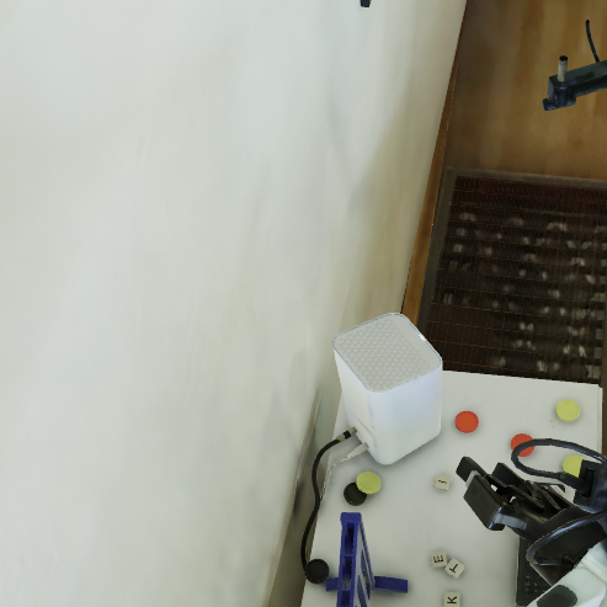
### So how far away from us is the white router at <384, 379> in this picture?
From the lens, the white router at <384, 379> is about 98.1 centimeters away.

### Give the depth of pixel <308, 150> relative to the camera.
Pixel <308, 150> appears at a camera distance of 103.9 centimeters.

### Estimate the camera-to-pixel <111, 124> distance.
The camera sees pixel <111, 124> at a depth of 56.1 centimeters.

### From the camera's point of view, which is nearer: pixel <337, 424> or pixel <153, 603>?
Comparing pixel <337, 424> and pixel <153, 603>, the smaller distance from the camera belongs to pixel <153, 603>.

